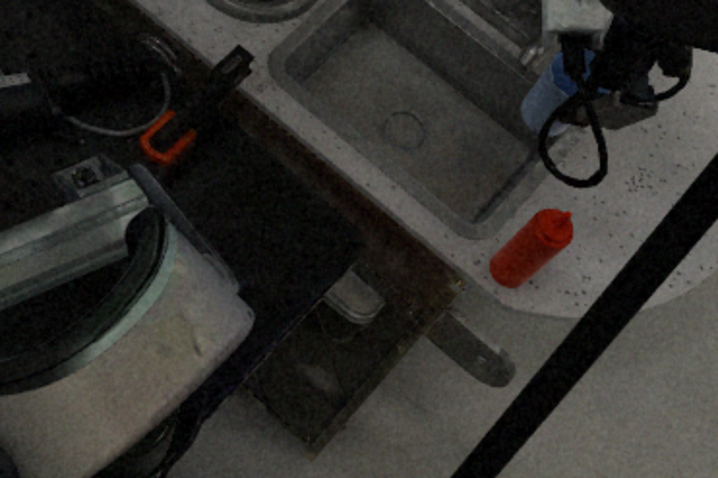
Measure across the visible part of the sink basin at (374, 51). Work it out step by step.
True size: about 25.3 cm
Edge pixels: (319, 6), (537, 187)
Size in the image = sqrt((537 - 319)^2 + (187 - 6)^2) = 283 px
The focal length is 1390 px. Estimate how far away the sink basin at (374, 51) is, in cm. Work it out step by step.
Distance = focal length * true size / size in the image = 1390 * 25.3 / 283 = 124.3 cm
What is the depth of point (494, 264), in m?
1.168
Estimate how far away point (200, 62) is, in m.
1.250
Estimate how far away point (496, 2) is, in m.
1.278
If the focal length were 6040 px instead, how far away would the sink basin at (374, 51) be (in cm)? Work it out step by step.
Distance = focal length * true size / size in the image = 6040 * 25.3 / 283 = 540.0 cm
